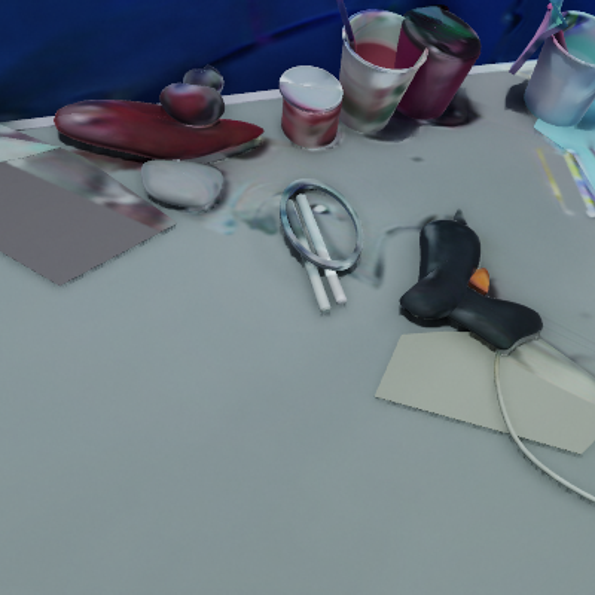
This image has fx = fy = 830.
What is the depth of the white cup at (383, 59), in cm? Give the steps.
True size ~ 10.0 cm
Endpoints: (379, 130), (387, 10)
Apparent size = sqrt((387 - 379)**2 + (130 - 10)**2) = 120 px
Distance from the camera = focal length * true size / apparent size = 830 * 10.0 / 120 = 69.2 cm
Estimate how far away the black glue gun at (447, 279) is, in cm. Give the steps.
True size ~ 10.8 cm
Endpoints: (419, 241), (498, 349)
Apparent size = sqrt((498 - 419)**2 + (349 - 241)**2) = 134 px
Distance from the camera = focal length * true size / apparent size = 830 * 10.8 / 134 = 66.9 cm
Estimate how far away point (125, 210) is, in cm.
62.1
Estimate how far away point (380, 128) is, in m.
0.735
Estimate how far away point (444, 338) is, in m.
0.633
